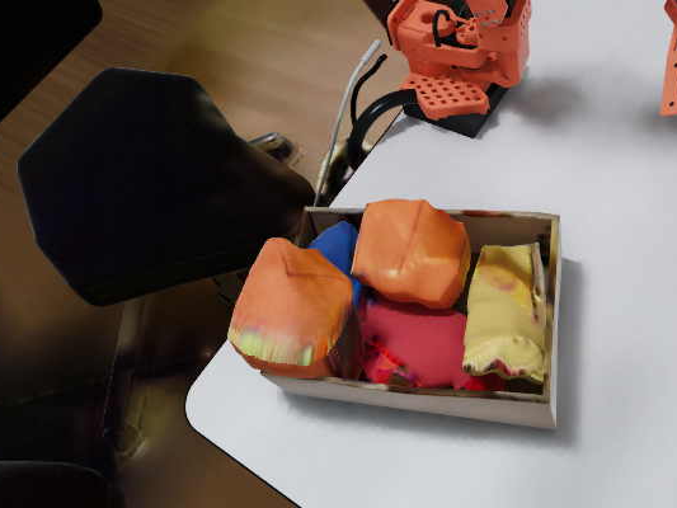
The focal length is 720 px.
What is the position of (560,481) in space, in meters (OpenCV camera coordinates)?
(0.158, 0.162, 0.515)

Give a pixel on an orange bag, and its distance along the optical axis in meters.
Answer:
(394, 253), 0.560 meters

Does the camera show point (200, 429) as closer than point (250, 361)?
No

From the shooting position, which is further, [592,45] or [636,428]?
[592,45]

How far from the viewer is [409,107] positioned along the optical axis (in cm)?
70.7

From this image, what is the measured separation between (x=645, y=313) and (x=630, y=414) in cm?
8.4

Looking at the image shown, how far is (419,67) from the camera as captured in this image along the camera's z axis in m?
0.69

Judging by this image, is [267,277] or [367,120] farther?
[367,120]

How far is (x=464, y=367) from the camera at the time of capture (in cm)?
51.0

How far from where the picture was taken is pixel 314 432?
57.4 cm

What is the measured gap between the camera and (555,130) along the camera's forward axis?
0.67m

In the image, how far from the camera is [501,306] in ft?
1.76

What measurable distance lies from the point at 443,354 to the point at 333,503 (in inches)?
5.48

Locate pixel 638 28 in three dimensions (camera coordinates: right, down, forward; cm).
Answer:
(29.4, -22.1, 71.1)

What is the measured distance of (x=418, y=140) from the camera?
702 millimetres

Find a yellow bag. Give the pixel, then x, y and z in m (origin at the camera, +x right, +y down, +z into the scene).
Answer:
(520,277), at (0.140, 0.018, 0.556)

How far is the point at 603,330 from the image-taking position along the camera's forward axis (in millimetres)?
564

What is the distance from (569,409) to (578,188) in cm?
20.1

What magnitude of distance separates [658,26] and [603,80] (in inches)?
3.35
